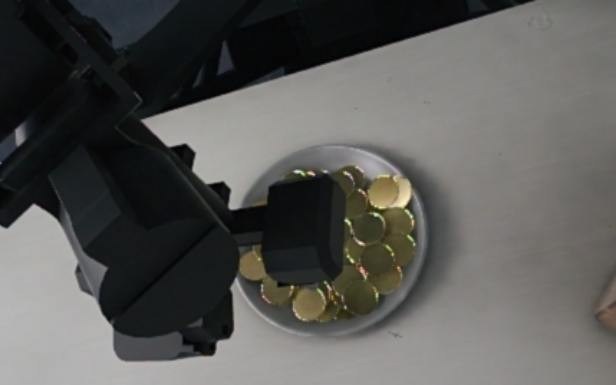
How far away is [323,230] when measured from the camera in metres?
0.293

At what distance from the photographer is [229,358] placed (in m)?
0.533

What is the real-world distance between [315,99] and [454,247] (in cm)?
22.8

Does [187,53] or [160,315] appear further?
[187,53]

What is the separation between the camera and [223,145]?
630 millimetres

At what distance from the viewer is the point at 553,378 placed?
458 mm

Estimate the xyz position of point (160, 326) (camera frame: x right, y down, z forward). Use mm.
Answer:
(-59, 54, 210)

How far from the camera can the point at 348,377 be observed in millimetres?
498

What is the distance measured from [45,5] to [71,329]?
484mm

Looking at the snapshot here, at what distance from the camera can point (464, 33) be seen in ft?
1.978

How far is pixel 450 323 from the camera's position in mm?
494

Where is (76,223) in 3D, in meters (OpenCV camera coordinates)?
(-0.080, 0.011, 0.181)

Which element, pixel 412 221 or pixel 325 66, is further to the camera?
pixel 325 66

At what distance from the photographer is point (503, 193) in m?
0.527

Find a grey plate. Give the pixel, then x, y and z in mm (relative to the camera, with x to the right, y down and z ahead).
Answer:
(286, 318), at (-22, 124, 526)

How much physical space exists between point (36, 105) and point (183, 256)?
9.1 cm

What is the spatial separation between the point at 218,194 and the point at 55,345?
0.391 meters

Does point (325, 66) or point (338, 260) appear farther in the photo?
point (325, 66)
